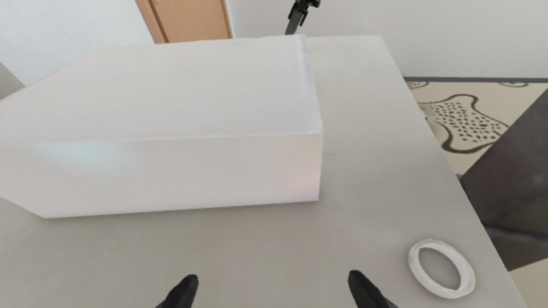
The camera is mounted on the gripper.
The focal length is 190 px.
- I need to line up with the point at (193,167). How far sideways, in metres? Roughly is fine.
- Left: 0.07 metres
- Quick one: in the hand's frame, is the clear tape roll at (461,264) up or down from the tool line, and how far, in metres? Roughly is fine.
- Down: 0.05 metres
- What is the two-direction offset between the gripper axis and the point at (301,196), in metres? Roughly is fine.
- Right: 0.03 metres, down: 0.03 metres
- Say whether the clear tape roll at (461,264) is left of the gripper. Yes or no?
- No
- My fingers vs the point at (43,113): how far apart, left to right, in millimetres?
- Left: 223 millimetres
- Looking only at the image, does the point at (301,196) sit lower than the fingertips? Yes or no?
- No
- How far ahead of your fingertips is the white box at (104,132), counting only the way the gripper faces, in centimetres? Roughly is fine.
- 9 centimetres
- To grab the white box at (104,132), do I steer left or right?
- Left
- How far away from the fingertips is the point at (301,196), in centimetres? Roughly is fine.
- 13 centimetres
